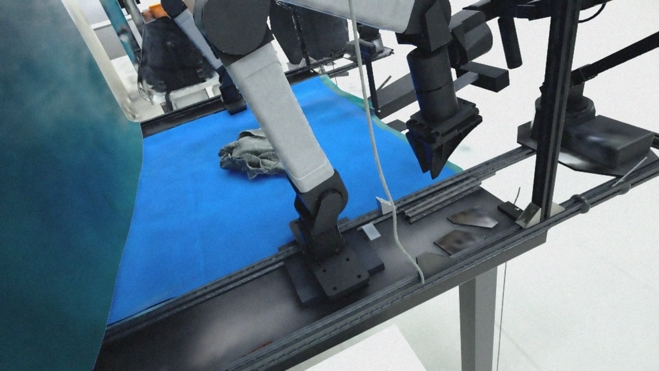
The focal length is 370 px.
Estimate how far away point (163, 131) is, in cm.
128.5
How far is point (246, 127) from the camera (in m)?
1.18
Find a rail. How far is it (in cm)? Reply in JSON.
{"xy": [469, 186], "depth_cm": 67.5}
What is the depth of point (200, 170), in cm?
100.2
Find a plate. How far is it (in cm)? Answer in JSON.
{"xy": [476, 212], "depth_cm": 64.1}
